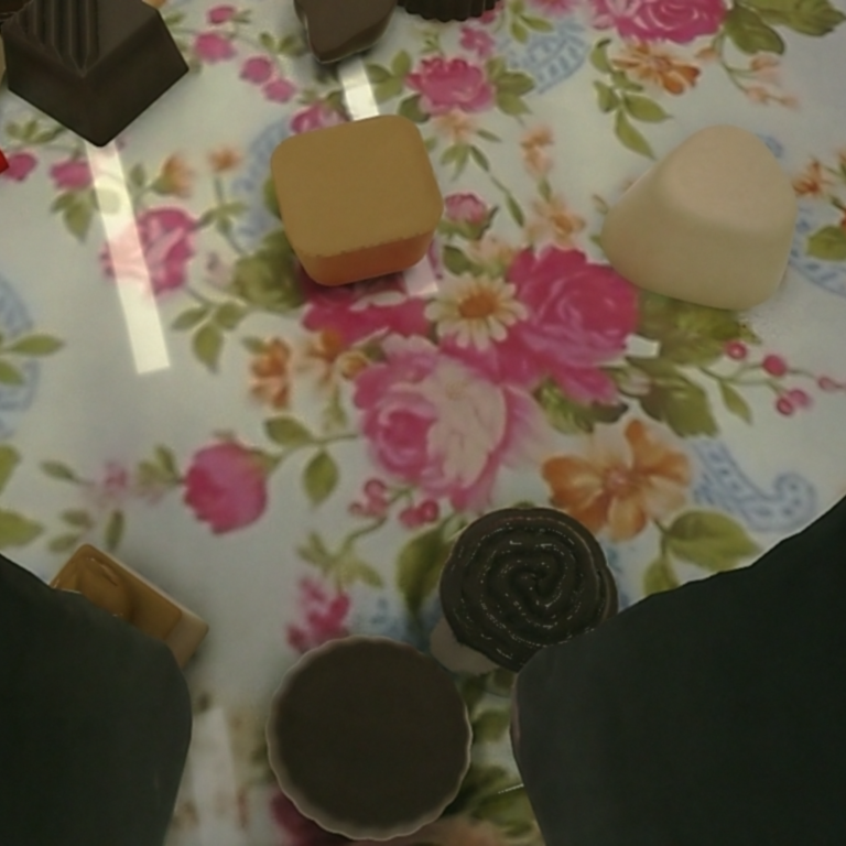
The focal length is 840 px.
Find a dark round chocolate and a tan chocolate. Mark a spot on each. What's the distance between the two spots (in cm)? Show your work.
Dark round chocolate: at (365, 739), depth ≈ 10.9 cm
Tan chocolate: at (365, 227), depth ≈ 14.2 cm
Offset in the image plane ≈ 7.4 cm
Depth offset = 14.2 − 10.9 = 3.3 cm
Distance = √(offset in the image plane² + depth offset²) = √(7.4² + 3.3²) = 8.1 cm
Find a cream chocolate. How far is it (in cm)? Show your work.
Location: (717, 226)
Opposite edges: (651, 167), (775, 291)
Span in the image = √((775 − 651)² + (291 − 167)²) = 175 px
True span ≈ 3.2 cm
Depth = focal length × true span / span in the image = 840 × 3.2 / 175 = 15.4 cm
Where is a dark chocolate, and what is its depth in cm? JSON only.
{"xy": [132, 49], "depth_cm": 16.2}
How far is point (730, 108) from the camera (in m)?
0.174
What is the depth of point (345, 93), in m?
0.175
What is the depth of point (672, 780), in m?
0.063
